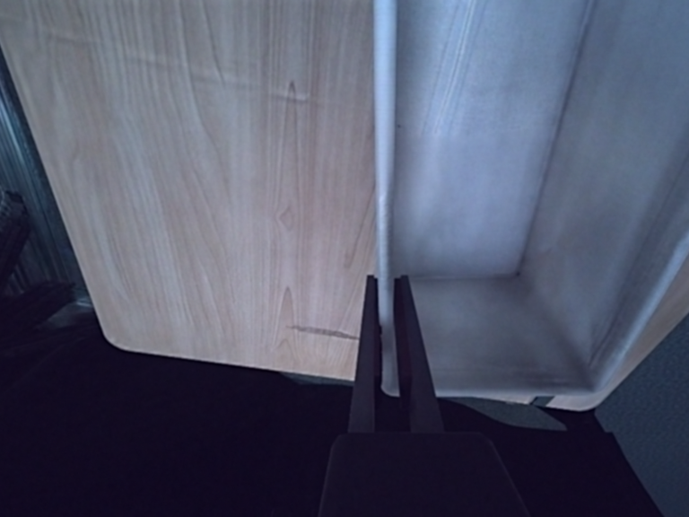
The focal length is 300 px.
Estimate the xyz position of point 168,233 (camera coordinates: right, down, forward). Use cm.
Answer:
(-15.2, -2.2, 28.7)

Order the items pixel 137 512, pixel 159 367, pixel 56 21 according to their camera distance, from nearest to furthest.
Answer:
pixel 56 21 < pixel 137 512 < pixel 159 367

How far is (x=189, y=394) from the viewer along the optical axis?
1.20m

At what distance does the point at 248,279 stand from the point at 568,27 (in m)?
0.29

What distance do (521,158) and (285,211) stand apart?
0.18 meters

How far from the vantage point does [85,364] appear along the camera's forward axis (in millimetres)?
1159

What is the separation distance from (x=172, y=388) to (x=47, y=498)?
374mm

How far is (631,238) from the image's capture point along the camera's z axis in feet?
0.36

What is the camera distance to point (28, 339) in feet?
3.45

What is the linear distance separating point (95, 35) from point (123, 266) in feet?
0.61

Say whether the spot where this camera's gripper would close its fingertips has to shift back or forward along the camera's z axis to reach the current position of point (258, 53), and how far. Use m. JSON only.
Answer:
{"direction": "forward", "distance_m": 0.061}

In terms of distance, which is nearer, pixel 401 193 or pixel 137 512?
pixel 401 193

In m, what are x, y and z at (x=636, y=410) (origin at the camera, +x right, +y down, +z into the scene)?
(1.436, 0.742, 1.325)

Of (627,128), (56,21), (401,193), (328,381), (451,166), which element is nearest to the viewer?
(627,128)

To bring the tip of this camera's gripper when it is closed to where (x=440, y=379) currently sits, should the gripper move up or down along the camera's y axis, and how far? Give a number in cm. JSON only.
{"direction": "down", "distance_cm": 4.1}

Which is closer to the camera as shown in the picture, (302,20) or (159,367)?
(302,20)

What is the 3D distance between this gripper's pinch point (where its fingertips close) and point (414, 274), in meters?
0.07

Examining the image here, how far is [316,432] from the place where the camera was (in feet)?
4.06

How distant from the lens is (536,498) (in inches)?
47.01

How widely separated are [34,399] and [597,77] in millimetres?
1487

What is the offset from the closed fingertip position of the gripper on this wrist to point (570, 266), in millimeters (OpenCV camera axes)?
(97, -13, 1)

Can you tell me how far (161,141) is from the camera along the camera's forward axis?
0.802 feet

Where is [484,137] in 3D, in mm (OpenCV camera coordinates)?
(75, -64, 152)

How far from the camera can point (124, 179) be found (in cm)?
26.4

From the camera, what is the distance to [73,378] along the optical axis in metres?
1.12

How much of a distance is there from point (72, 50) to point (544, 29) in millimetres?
285
